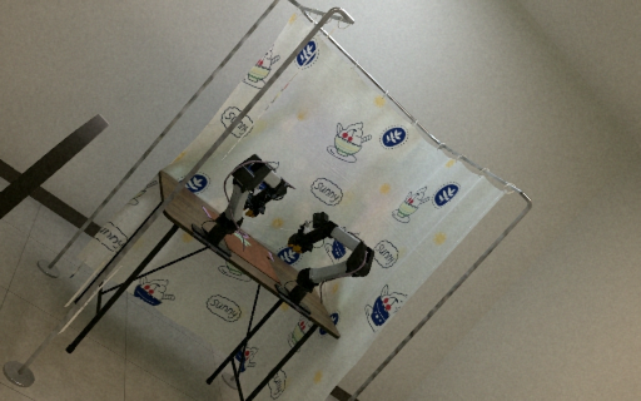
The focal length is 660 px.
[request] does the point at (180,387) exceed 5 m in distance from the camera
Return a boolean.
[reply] false
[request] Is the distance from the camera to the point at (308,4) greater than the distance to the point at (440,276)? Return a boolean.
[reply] false
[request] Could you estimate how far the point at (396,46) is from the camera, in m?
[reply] around 4.01 m
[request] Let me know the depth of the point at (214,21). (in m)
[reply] around 3.69 m
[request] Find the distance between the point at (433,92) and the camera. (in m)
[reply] around 4.17 m
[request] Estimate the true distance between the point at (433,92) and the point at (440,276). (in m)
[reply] around 1.31 m
